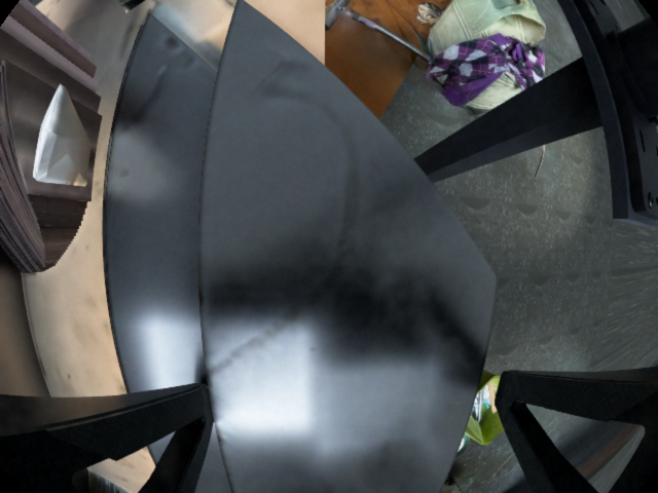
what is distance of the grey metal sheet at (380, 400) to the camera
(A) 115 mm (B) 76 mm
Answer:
(B) 76 mm
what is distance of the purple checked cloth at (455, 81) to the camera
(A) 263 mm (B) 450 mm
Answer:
(B) 450 mm
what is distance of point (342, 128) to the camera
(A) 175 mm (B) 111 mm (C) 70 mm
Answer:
(C) 70 mm
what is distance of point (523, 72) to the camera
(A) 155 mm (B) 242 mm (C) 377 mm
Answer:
(C) 377 mm
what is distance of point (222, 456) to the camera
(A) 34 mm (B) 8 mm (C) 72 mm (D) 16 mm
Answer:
(C) 72 mm
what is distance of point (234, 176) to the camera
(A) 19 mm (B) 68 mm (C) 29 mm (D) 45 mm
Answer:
(B) 68 mm
